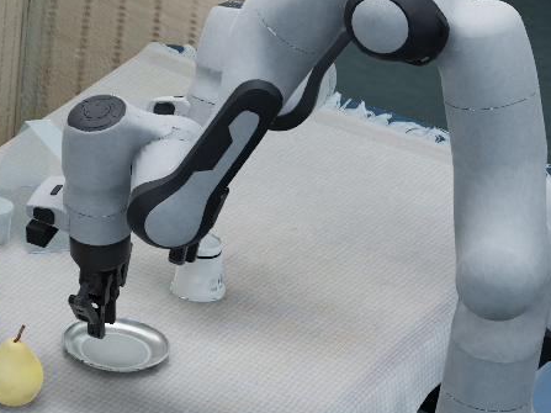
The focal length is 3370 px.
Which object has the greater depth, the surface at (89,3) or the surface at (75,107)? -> the surface at (89,3)
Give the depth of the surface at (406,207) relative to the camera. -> about 15.6 feet
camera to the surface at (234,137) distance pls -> about 12.8 feet
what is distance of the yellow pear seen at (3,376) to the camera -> about 13.5 feet
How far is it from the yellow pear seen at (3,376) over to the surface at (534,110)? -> about 2.5 feet
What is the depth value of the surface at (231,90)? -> about 12.8 feet
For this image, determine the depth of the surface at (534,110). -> about 12.6 feet
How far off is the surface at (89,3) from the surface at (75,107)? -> about 4.4 feet
